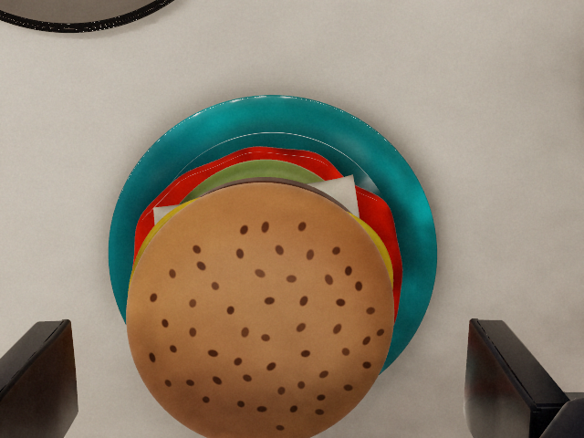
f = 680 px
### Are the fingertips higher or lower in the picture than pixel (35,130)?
lower

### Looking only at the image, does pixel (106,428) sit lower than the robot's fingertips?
yes

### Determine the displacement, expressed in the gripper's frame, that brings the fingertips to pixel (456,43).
5.4 cm right, 6.7 cm up, 7.1 cm forward

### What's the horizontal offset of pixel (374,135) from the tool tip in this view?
2.8 cm right

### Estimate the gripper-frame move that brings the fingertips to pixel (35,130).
7.5 cm left, 4.1 cm up, 7.0 cm forward

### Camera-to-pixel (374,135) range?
19.9 cm

